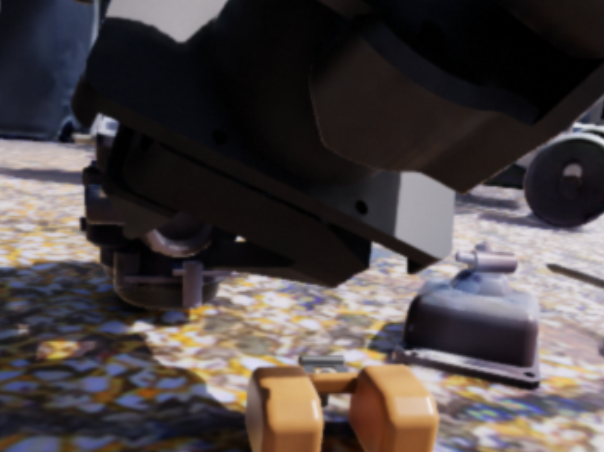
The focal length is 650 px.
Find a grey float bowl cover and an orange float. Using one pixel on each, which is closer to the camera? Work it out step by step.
Grey float bowl cover: pixel (451, 335), depth ≈ 26.7 cm
Orange float: pixel (275, 401), depth ≈ 17.0 cm
Compare the depths: 17.0 < 26.7
Closer: orange float
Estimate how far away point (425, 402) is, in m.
0.180
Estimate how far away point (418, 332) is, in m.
0.271
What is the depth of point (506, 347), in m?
0.262
